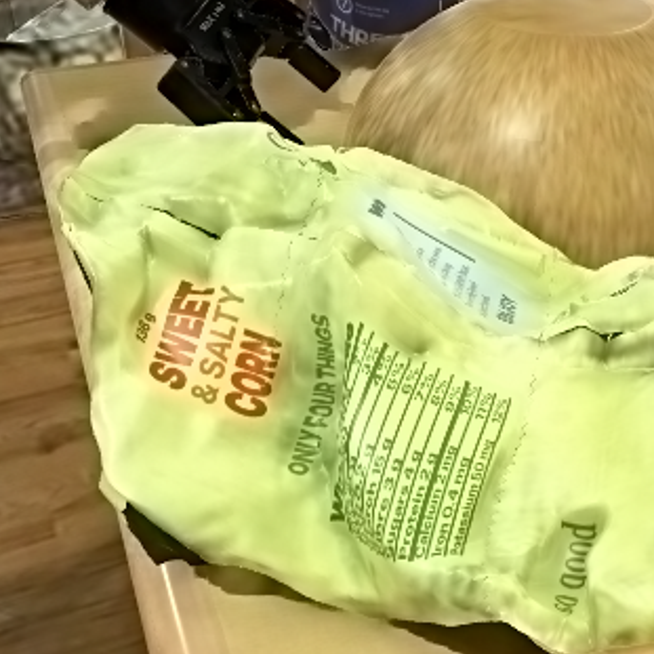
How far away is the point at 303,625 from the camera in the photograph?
1.248 ft

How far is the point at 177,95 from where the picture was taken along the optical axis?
2.243ft

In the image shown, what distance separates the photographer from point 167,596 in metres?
0.397

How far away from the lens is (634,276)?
43.6 centimetres

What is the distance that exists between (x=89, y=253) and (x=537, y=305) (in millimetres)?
200

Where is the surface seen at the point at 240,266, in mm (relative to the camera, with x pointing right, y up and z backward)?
(-33, 24, -401)

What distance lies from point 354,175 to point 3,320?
1693mm

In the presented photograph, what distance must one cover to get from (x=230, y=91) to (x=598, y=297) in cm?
35.3

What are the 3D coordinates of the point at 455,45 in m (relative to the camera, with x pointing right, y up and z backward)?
(0.074, 0.162, -0.573)

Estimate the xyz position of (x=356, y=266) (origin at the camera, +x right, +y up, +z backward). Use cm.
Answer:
(1.1, 2.3, -37.5)

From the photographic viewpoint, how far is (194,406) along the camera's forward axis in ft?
1.275

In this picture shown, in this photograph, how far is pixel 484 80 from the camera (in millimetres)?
548

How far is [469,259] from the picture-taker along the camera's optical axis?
46.2cm

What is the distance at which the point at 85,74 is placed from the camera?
0.894m

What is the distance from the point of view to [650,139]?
0.527 m
